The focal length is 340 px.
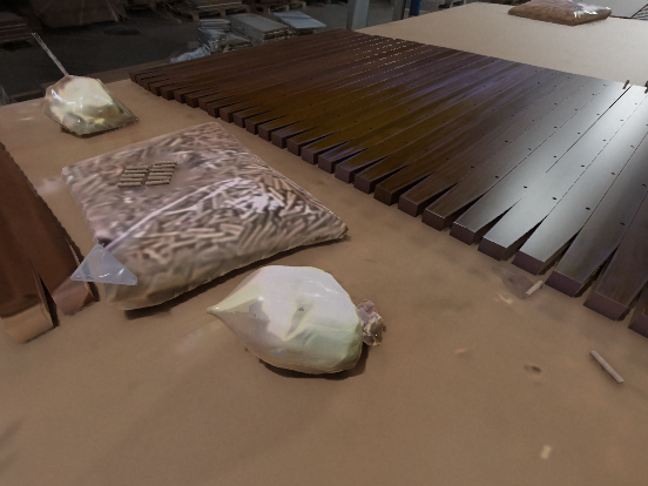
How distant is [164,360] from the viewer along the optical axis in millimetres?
305

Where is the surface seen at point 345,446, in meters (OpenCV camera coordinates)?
(0.016, 0.155, 0.260)

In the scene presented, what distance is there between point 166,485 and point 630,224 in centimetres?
56.9

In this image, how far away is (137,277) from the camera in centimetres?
32.0

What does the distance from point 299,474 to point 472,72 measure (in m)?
0.999

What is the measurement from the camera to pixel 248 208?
39.1 cm

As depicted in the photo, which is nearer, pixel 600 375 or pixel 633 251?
pixel 600 375

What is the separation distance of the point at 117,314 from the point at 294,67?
81.3cm

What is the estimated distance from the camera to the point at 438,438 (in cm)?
26.7

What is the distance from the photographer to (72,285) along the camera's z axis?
0.337m

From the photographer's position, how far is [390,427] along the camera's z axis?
271 mm

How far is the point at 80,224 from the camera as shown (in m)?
0.444

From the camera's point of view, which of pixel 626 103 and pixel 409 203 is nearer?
pixel 409 203

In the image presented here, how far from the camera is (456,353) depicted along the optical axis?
1.059 feet

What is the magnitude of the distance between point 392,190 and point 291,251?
173 mm

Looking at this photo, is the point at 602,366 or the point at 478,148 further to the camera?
the point at 478,148

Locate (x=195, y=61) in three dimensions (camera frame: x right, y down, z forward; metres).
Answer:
(-0.366, -0.515, 0.955)

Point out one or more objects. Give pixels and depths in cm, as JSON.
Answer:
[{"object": "slat", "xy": [599, 135], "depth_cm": 63.7}, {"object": "white bag", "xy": [288, 321], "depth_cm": 25.8}]
